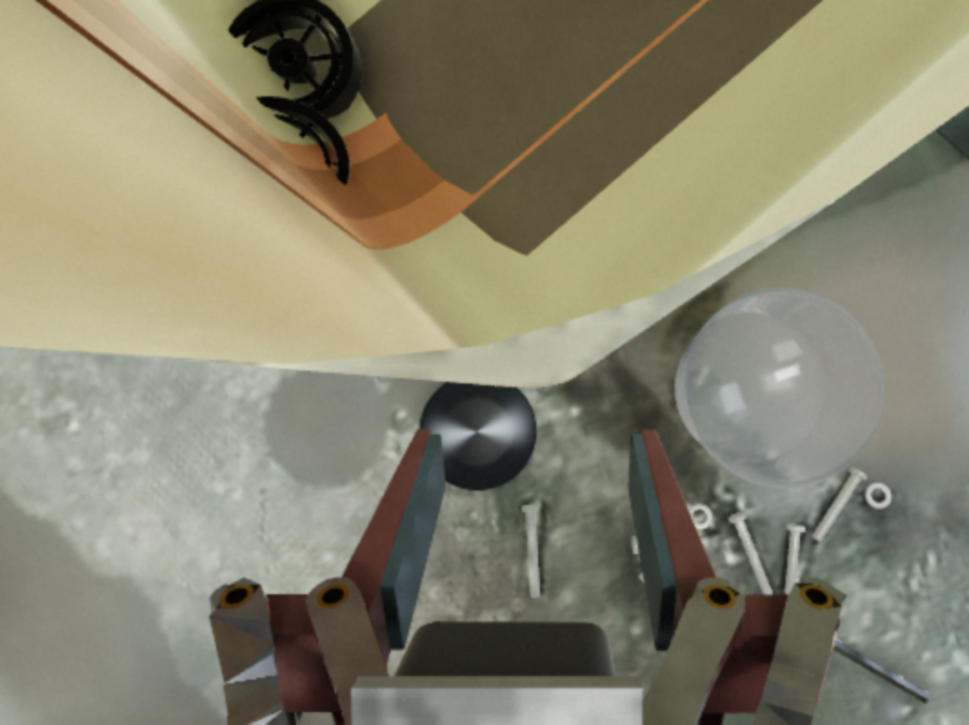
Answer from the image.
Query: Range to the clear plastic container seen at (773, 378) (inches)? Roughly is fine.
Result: Around 10 inches
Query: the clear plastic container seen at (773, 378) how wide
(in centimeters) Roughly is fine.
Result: Around 7 centimeters
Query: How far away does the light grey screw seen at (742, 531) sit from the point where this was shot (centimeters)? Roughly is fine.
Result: Around 25 centimeters
